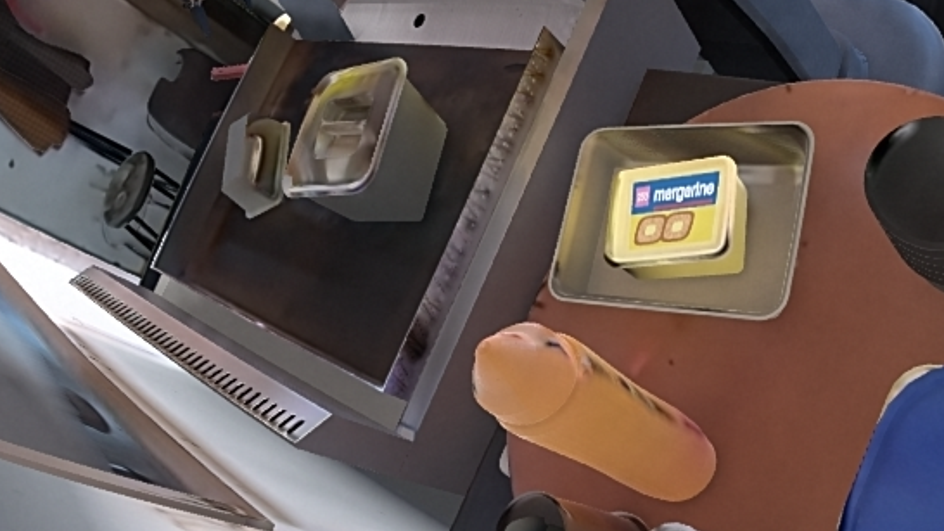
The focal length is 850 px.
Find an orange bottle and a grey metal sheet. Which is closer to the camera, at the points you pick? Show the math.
Orange bottle: at (628, 436), depth ≈ 59.6 cm
Grey metal sheet: at (318, 6), depth ≈ 119.3 cm
Depths: 59.6 < 119.3
Answer: orange bottle
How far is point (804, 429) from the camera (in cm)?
67.4
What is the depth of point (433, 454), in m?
0.851
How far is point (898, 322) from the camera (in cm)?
66.0
